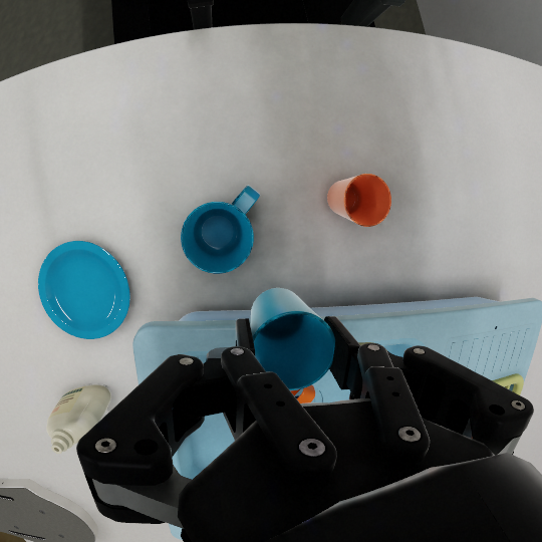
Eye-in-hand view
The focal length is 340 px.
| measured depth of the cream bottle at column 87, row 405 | 27.1 centimeters. |
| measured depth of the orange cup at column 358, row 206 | 29.9 centimeters. |
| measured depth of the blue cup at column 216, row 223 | 28.7 centimeters. |
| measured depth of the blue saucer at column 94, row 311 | 28.8 centimeters. |
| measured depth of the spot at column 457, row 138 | 30.5 centimeters. |
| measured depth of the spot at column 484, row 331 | 26.3 centimeters. |
